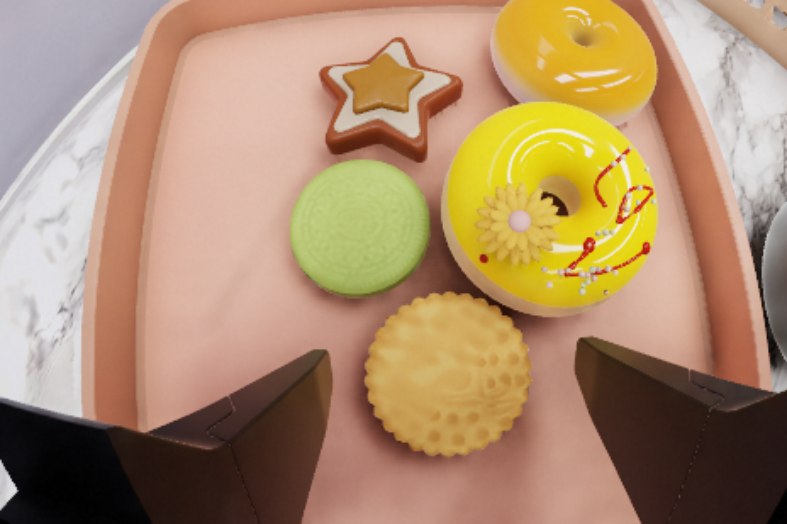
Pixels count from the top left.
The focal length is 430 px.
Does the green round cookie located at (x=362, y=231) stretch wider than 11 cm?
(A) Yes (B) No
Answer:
B
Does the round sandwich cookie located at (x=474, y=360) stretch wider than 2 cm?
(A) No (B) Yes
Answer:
B
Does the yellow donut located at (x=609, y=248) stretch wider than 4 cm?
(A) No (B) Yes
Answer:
B
